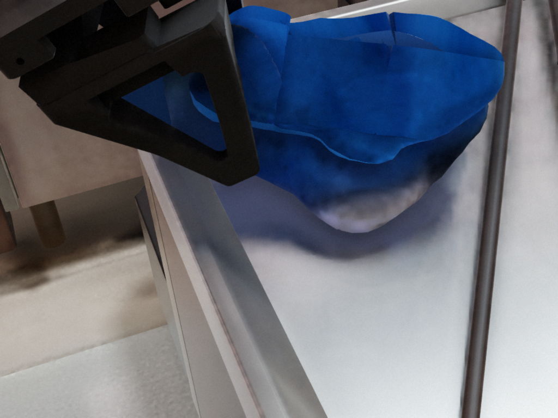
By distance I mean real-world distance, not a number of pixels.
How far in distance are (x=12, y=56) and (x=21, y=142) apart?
101.9cm

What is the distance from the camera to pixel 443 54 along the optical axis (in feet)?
0.954

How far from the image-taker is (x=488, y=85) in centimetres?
29.3

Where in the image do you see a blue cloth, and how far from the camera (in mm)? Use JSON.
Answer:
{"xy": [362, 147], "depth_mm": 292}

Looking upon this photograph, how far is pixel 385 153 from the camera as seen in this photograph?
0.292m

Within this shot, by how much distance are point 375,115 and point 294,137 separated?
3.5cm

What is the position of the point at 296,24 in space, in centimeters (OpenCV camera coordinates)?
(0.6, -6.8, 30.8)

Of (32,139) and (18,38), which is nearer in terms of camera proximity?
(18,38)

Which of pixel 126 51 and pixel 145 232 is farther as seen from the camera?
pixel 145 232

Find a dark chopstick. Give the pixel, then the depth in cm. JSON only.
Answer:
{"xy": [492, 197], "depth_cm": 31.3}

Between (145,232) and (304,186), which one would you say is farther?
(145,232)

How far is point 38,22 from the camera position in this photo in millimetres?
240

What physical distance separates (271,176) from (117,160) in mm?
1013

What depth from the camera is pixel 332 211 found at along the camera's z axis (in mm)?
303

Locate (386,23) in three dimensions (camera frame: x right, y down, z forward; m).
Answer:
(0.040, -0.069, 0.309)

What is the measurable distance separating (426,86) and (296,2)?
987mm

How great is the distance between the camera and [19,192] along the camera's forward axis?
127.3cm

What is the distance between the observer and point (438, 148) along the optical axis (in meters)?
0.307

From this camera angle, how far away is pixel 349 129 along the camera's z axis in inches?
11.48
